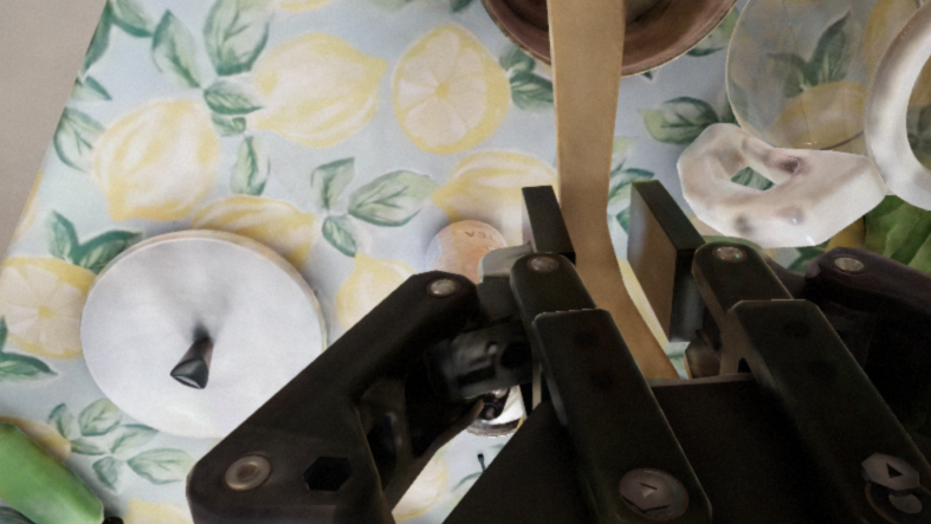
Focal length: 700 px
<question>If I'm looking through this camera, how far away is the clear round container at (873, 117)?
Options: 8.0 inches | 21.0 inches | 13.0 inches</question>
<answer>13.0 inches</answer>
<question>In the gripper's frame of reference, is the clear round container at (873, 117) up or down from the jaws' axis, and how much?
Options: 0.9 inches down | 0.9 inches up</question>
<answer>0.9 inches down</answer>
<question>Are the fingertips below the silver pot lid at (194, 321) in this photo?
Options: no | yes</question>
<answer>no</answer>
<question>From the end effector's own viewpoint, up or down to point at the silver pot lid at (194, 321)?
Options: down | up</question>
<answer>down</answer>
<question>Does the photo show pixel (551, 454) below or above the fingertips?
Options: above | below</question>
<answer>below</answer>
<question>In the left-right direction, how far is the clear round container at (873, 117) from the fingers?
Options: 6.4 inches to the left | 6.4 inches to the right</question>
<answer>6.4 inches to the right</answer>
